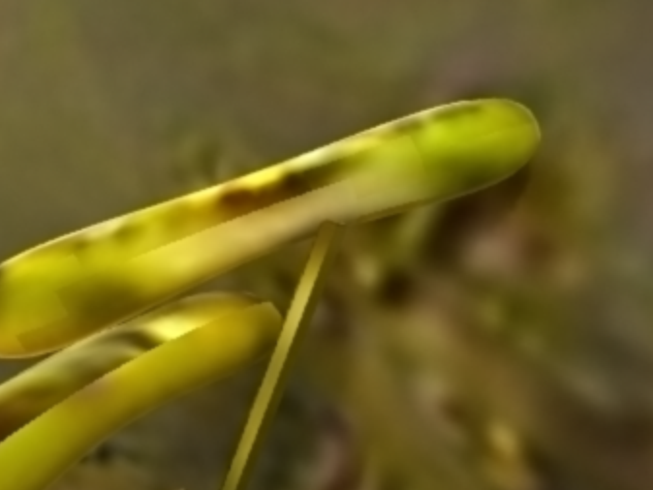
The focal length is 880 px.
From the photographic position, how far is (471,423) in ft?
0.814

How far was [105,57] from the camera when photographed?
0.273 m

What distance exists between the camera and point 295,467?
0.278 m

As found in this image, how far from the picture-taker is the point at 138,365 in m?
0.160

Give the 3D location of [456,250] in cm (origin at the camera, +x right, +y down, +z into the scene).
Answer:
(3.4, 0.2, 23.9)

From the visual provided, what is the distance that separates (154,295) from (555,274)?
10.5 cm

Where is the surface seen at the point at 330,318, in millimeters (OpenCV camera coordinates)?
(1, 22, 260)

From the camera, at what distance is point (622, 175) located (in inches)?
8.54

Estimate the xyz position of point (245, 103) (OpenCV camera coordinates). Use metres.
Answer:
(-0.024, -0.039, 0.256)

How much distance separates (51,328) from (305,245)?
0.101 m

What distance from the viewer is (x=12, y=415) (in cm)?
13.5

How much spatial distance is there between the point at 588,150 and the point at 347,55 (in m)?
0.066

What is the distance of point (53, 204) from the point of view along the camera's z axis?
29.5cm

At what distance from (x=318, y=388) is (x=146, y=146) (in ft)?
0.299

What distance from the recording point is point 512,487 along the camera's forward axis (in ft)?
0.812

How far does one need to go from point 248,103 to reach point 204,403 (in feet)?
0.327

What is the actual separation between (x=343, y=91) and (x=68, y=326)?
0.345 feet

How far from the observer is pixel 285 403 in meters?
0.274
